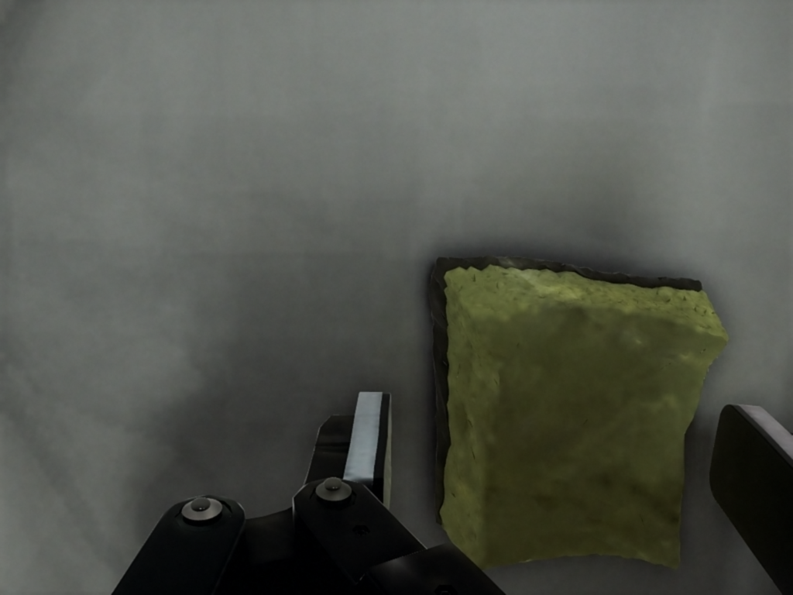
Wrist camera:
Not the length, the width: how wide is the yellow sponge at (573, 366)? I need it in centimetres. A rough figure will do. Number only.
5

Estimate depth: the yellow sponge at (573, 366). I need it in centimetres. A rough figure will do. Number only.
15

